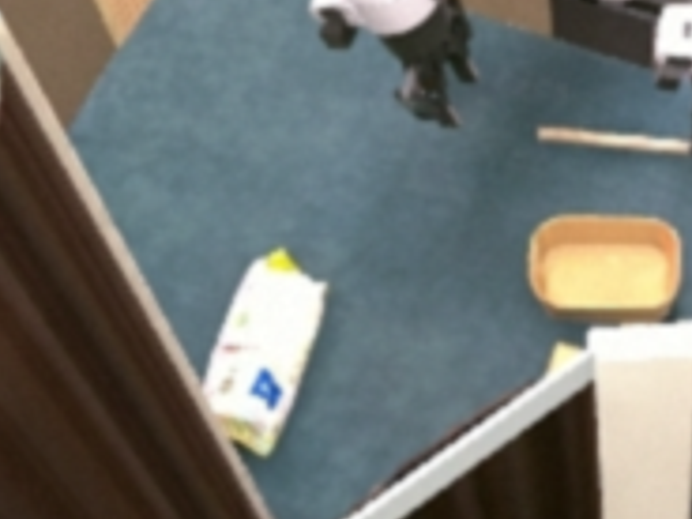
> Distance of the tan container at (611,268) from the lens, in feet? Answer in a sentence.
It's 6.5ft away.
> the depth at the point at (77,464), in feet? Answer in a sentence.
It's about 3.8ft away.
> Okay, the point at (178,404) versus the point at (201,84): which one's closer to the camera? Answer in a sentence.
The closer one is the point at (178,404).
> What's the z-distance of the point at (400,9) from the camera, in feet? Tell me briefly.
Depth: 5.6ft.
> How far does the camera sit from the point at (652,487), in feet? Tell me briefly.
Approximately 3.2ft.
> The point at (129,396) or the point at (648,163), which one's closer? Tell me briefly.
Closer: the point at (129,396)
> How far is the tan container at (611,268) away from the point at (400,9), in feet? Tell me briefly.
Close to 1.5ft.
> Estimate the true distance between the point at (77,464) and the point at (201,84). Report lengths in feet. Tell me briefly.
approx 3.7ft
